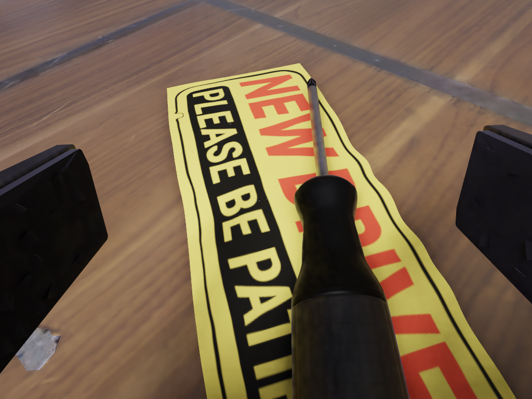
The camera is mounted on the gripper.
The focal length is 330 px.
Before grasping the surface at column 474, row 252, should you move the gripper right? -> yes
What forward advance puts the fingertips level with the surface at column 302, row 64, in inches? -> 8.0in
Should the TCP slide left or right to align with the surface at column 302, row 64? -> right
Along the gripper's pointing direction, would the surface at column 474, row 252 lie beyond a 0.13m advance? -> no
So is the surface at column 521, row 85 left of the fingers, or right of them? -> right
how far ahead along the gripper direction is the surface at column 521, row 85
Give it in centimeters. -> 16.4cm
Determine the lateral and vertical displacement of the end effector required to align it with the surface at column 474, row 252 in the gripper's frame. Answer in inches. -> right by 3.6in; down by 2.2in
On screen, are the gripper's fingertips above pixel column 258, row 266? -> yes
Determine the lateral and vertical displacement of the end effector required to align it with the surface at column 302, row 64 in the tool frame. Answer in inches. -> right by 0.9in; up by 0.5in
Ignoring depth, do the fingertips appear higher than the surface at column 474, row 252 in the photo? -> yes
